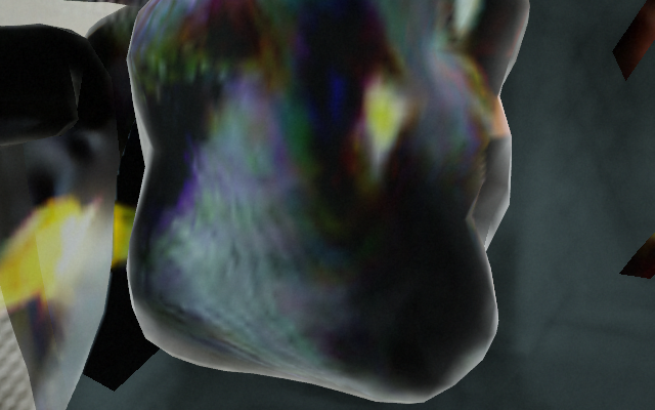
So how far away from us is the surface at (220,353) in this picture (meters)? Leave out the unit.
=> 0.129
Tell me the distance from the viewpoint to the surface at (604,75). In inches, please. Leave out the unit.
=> 6.6
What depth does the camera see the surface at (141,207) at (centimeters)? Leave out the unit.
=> 12.6
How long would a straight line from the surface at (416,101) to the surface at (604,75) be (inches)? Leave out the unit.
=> 3.1
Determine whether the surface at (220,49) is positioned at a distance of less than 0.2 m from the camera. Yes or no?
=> yes
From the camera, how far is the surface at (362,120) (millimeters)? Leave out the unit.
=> 108
